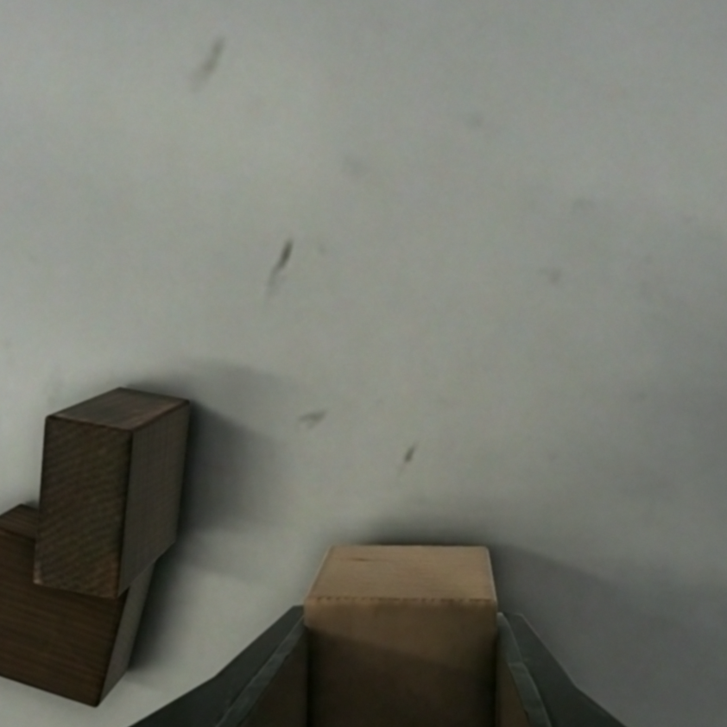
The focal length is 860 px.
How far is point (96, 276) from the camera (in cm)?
16.5
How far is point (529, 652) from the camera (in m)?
0.125
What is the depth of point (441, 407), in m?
0.166
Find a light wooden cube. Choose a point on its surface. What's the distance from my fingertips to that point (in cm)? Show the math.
Where the fingertips would meet: at (404, 595), depth ≈ 14.6 cm
Light wooden cube: at (377, 603), depth ≈ 13.3 cm
Ahead = object depth - fingertip depth = 13.3 - 14.6 = -1.3 cm
Right of the fingertips ≈ -0.4 cm
Down from the fingertips ≈ -0.1 cm
Total distance = √(ahead² + right² + down²) = √((-1.3)² + (-0.4)² + (-0.1)²) = 1.4 cm
